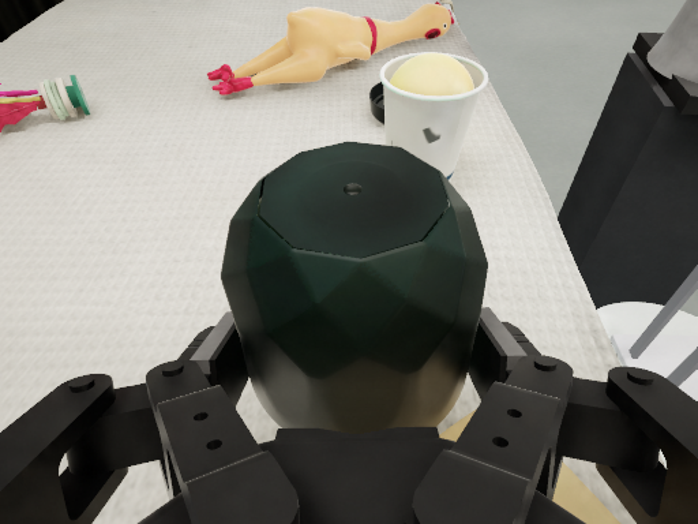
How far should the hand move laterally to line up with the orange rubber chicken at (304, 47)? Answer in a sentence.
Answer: The off-center distance of the orange rubber chicken from the gripper centerline is 0.058 metres left.
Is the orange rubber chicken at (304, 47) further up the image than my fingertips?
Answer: Yes.
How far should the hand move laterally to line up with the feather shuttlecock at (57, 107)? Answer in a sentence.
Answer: The off-center distance of the feather shuttlecock from the gripper centerline is 0.289 metres left.
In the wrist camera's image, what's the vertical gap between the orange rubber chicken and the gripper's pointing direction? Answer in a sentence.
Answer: In the eye-in-hand camera, the up/down gap between the gripper's aim and the orange rubber chicken is 0.163 metres up.
